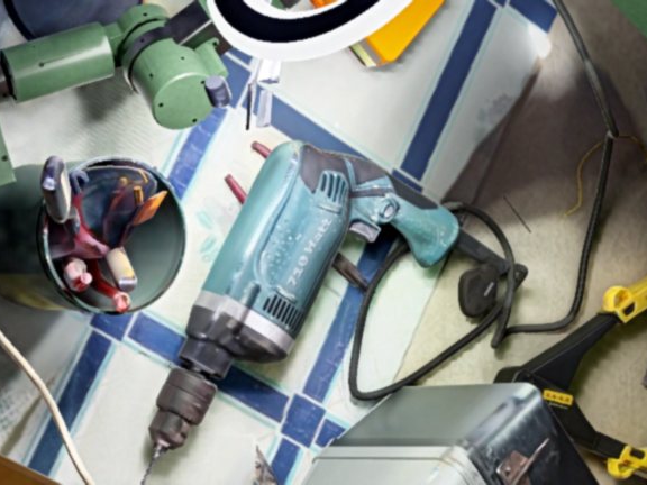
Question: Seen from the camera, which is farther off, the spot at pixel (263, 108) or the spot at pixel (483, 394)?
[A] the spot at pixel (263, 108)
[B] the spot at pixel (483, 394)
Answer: [B]

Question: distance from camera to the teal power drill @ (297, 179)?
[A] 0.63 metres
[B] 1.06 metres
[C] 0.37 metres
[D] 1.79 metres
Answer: [D]

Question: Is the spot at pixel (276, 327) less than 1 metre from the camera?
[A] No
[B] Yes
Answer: [A]

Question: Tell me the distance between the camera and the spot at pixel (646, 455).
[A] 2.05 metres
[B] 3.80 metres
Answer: [A]

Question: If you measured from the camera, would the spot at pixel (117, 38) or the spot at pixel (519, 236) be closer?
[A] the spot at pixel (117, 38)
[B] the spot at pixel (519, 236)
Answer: [A]

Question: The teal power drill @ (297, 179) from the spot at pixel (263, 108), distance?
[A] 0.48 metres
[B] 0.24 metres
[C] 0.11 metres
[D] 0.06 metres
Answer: [B]

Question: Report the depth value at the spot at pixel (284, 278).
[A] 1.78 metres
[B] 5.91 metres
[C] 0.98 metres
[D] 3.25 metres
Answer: [A]

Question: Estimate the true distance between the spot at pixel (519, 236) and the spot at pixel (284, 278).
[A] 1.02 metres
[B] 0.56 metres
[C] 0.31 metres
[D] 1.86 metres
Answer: [C]

